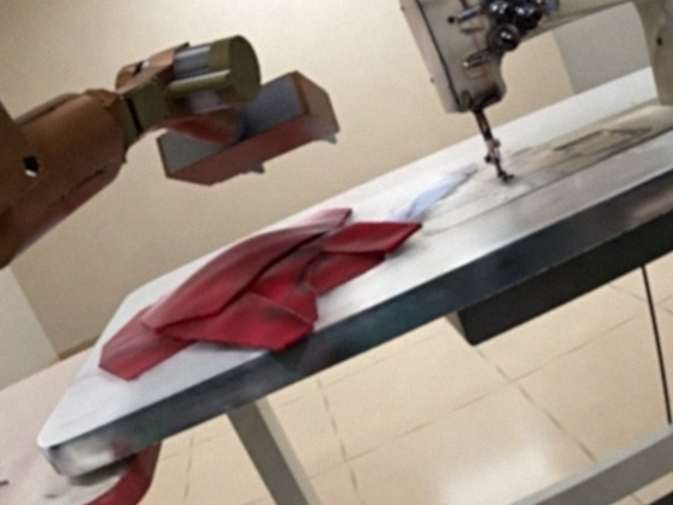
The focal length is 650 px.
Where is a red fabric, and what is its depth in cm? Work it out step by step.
Pixel: (280, 283)
Opposite edges: (122, 379), (381, 221)
Size in the image = √((381 − 122)² + (379 − 221)²) = 303 px
Real size ≈ 28.1 cm
Depth = focal length × real size / size in the image = 650 × 28.1 / 303 = 60.3 cm
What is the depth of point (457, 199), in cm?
64.0
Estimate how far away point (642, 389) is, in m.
1.430
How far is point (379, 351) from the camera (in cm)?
236.3
